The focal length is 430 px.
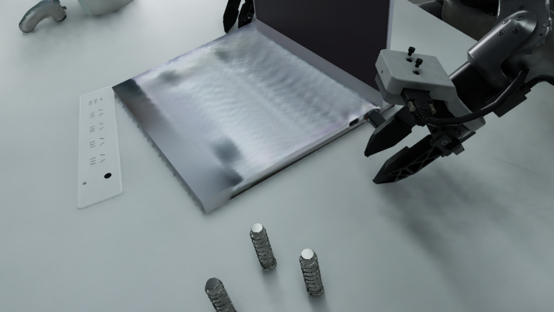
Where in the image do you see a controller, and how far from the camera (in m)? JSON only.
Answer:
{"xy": [56, 10], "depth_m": 1.049}

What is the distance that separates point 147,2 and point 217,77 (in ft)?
1.65

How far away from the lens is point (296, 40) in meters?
0.68

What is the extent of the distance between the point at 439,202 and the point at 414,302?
0.12 metres

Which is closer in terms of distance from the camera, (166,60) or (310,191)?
(310,191)

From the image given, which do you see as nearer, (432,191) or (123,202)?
(432,191)

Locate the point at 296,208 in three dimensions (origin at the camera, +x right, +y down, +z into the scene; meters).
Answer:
(0.021, 0.059, 0.483)

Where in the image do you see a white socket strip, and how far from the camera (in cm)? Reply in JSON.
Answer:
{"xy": [99, 123], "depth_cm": 68.1}

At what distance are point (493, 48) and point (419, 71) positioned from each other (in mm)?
62

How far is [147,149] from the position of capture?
2.012ft

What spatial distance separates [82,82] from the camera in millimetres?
804

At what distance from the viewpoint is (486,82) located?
36.6 centimetres

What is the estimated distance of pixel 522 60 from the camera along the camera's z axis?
348 millimetres

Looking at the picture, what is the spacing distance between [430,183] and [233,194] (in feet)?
0.74

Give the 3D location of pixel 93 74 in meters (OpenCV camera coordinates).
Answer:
(-0.350, -0.156, 0.820)

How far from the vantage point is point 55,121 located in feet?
2.35

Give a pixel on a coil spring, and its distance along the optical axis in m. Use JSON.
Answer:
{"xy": [318, 266], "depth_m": 0.372}

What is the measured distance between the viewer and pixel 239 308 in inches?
15.93

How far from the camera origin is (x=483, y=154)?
49.3cm

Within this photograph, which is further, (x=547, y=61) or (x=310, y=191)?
(x=310, y=191)
